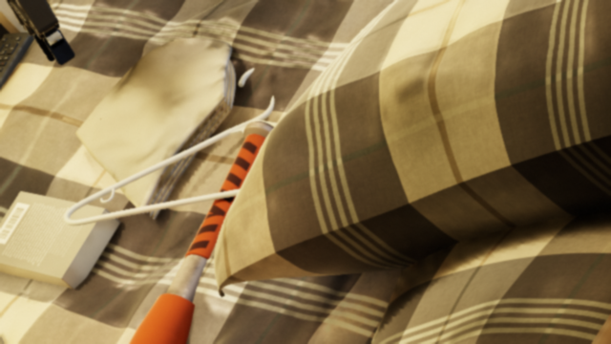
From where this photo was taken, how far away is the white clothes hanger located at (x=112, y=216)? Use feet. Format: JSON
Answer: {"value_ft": 8.2}
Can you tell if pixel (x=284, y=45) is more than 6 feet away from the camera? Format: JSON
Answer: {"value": true}
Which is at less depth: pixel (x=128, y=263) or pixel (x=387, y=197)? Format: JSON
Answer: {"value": "pixel (x=387, y=197)"}
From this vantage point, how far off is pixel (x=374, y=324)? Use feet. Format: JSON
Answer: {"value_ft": 7.2}
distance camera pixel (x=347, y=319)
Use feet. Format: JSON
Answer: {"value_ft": 7.2}
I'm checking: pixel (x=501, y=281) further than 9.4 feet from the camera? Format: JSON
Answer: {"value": false}
